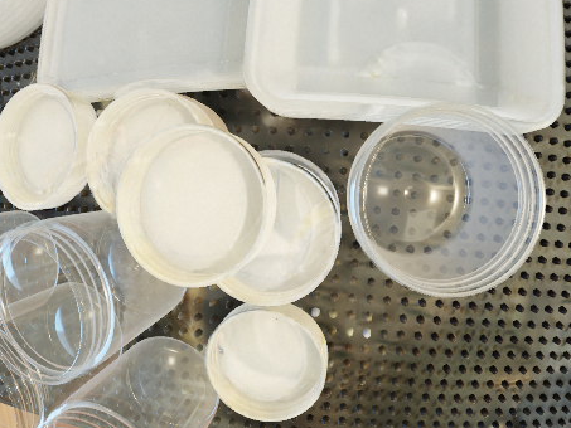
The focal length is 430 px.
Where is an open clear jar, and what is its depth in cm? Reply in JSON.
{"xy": [406, 185], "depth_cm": 20.5}
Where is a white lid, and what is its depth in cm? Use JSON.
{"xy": [261, 369], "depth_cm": 22.3}
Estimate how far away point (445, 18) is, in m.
0.18
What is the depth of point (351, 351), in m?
0.23
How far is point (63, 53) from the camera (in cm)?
16.9
